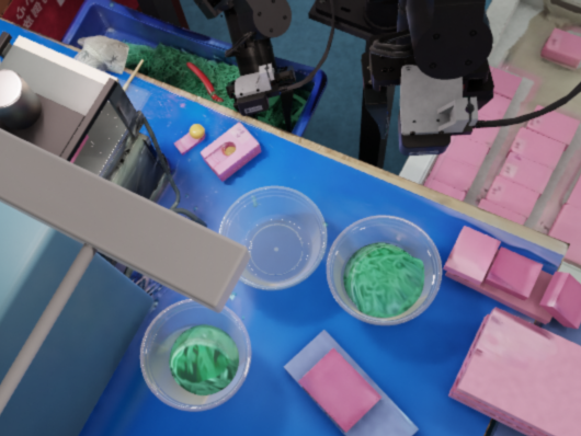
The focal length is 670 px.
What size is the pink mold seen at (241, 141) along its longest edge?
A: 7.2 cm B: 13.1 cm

A

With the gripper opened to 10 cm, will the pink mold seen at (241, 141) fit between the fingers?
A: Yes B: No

A

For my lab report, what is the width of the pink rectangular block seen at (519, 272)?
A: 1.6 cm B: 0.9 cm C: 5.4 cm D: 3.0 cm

C

